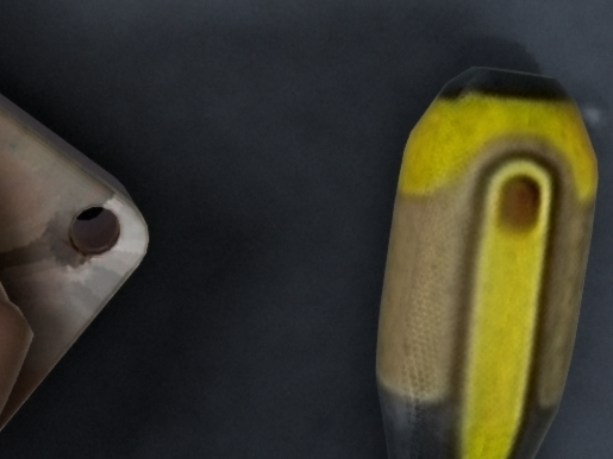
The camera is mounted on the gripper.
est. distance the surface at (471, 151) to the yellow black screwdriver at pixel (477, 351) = 2.6 centimetres
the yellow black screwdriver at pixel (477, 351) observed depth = 17.3 centimetres
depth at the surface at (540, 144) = 17.0 centimetres
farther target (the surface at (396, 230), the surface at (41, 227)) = the surface at (396, 230)
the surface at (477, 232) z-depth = 17.1 centimetres
